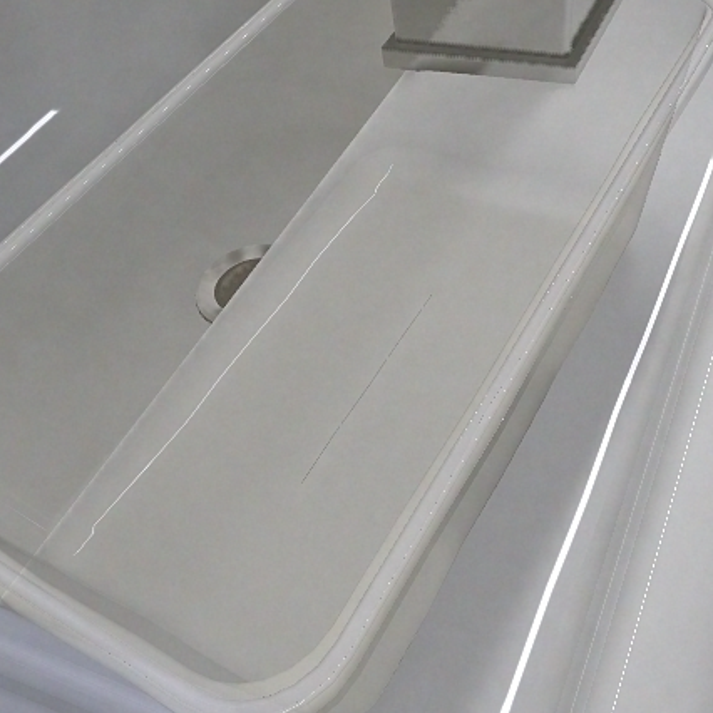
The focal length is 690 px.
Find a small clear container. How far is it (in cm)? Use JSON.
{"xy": [238, 210], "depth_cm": 13.7}
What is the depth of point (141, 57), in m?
0.45
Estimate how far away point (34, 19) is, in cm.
40.9
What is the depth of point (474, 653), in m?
0.10
